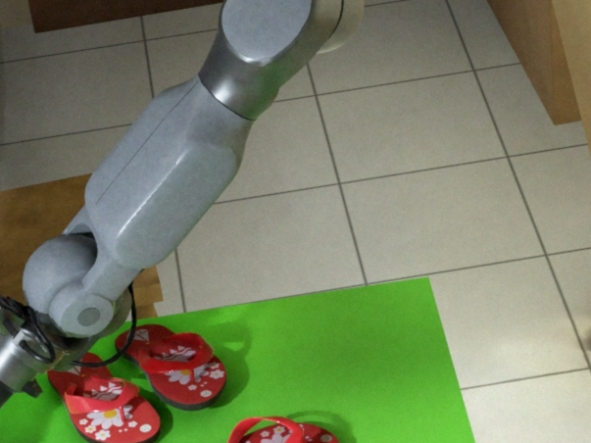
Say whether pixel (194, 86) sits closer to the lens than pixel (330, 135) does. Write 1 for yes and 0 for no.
1
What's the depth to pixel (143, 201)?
roughly 6.5 feet
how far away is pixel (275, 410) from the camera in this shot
roughly 7.1 feet
